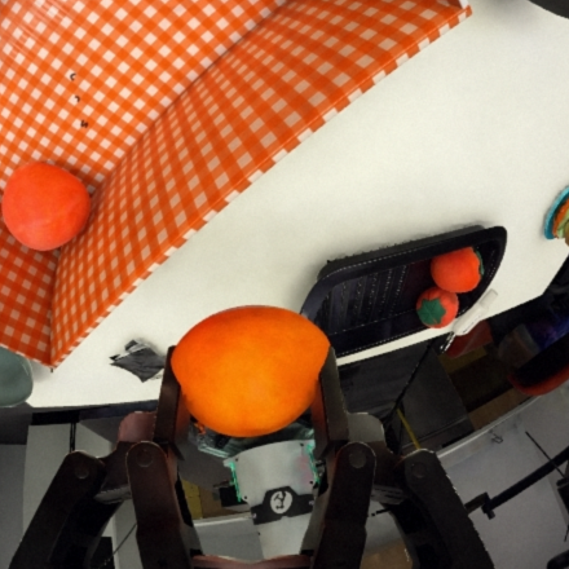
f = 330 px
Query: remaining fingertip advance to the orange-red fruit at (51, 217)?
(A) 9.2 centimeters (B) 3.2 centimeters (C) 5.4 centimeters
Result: (C)
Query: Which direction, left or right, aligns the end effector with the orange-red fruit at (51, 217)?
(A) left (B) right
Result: (A)
